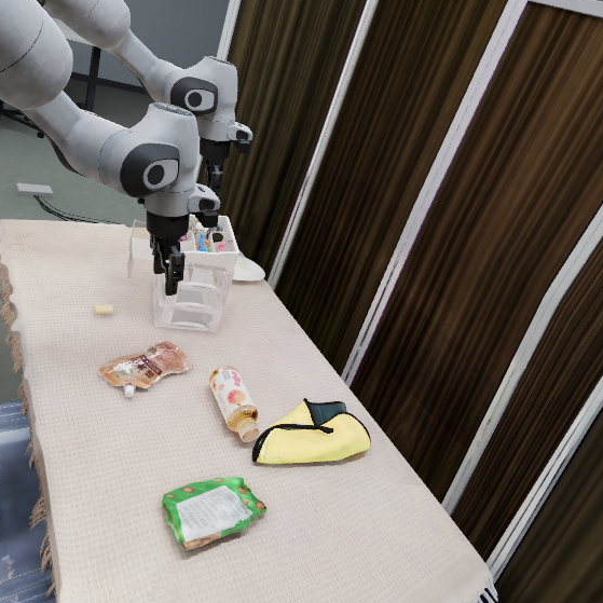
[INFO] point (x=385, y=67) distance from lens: 1.55 m
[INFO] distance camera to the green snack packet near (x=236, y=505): 0.87 m
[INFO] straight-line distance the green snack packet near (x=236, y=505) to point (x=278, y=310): 0.72 m
